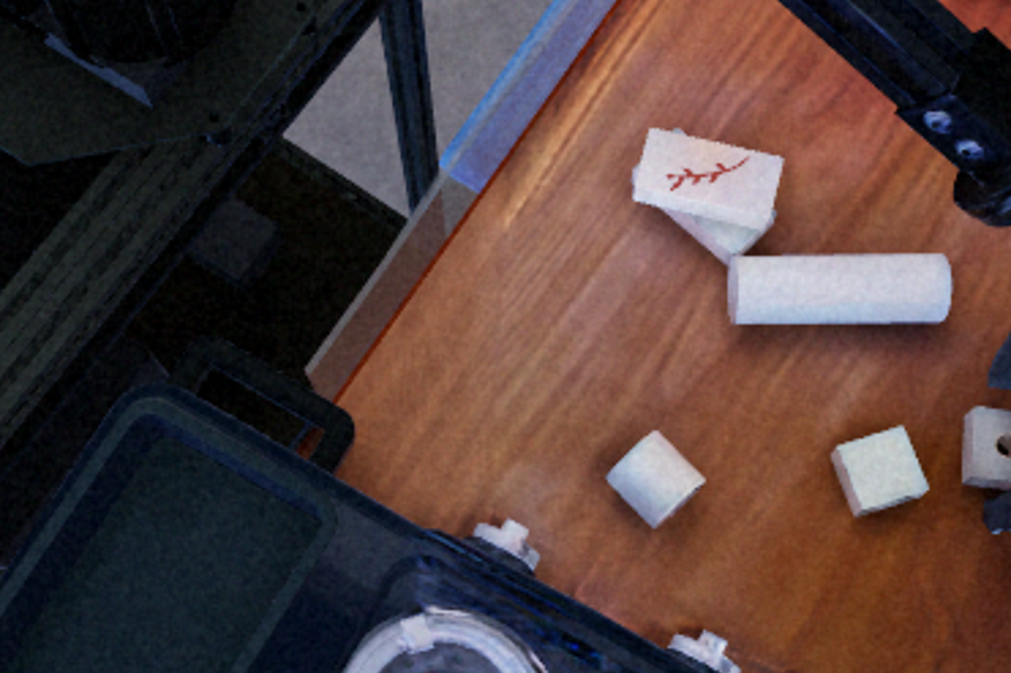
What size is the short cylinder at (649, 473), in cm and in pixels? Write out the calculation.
True span ≈ 3.1 cm
Edge pixels: (629, 451), (680, 506)
Apparent span = √((680 − 629)² + (506 − 451)²) = 75 px
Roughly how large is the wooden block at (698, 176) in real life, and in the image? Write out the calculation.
True span ≈ 6.0 cm
Edge pixels: (640, 163), (776, 194)
Apparent span = √((776 − 640)² + (194 − 163)²) = 139 px
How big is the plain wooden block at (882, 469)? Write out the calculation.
True span ≈ 3.3 cm
Edge pixels: (842, 483), (918, 458)
Apparent span = √((918 − 842)² + (483 − 458)²) = 80 px
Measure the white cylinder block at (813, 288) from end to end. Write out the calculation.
True span ≈ 9.3 cm
Edge pixels: (727, 288), (950, 288)
Apparent span = 950 − 727 = 223 px
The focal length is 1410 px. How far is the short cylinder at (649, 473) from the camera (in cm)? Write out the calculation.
Depth = focal length × true span ÷ apparent span = 1410 × 3.1 ÷ 75 = 58.3 cm
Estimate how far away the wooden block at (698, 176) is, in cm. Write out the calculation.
Depth = focal length × true span ÷ apparent span = 1410 × 6.0 ÷ 139 = 60.9 cm
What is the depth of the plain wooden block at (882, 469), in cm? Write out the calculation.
Depth = focal length × true span ÷ apparent span = 1410 × 3.3 ÷ 80 = 58.2 cm
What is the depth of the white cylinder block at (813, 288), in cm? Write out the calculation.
Depth = focal length × true span ÷ apparent span = 1410 × 9.3 ÷ 223 = 58.8 cm
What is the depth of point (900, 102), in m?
0.402
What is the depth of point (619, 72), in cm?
66.6
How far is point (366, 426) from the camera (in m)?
0.624
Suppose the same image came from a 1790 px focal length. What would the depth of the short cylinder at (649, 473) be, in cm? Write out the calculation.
Depth = focal length × true span ÷ apparent span = 1790 × 3.1 ÷ 75 = 74.0 cm
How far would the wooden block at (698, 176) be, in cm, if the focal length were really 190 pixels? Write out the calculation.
Depth = focal length × true span ÷ apparent span = 190 × 6.0 ÷ 139 = 8.2 cm
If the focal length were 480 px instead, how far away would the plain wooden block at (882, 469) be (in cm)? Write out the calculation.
Depth = focal length × true span ÷ apparent span = 480 × 3.3 ÷ 80 = 19.8 cm
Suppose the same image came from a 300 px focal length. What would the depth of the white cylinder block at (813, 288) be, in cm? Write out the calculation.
Depth = focal length × true span ÷ apparent span = 300 × 9.3 ÷ 223 = 12.5 cm
